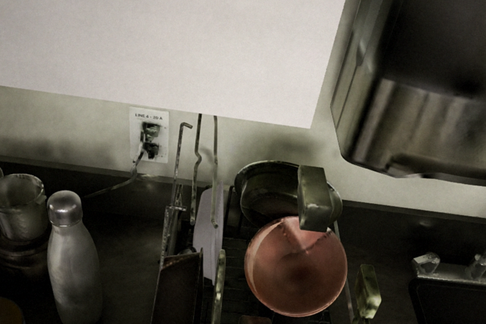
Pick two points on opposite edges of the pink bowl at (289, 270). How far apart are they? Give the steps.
Real size ≈ 15.0 cm
Opposite edges: (247, 248), (342, 284)
Size in pixels = sqrt((342 - 247)^2 + (284 - 248)^2) = 102 px
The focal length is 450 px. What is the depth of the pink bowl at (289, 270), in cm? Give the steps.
Distance = focal length * real size / size in pixels = 450 * 15.0 / 102 = 66.2 cm
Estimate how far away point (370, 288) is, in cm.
50.8
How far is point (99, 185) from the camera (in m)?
0.885
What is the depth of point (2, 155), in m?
0.864
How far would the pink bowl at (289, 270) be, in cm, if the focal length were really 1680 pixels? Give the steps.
Distance = focal length * real size / size in pixels = 1680 * 15.0 / 102 = 247.1 cm
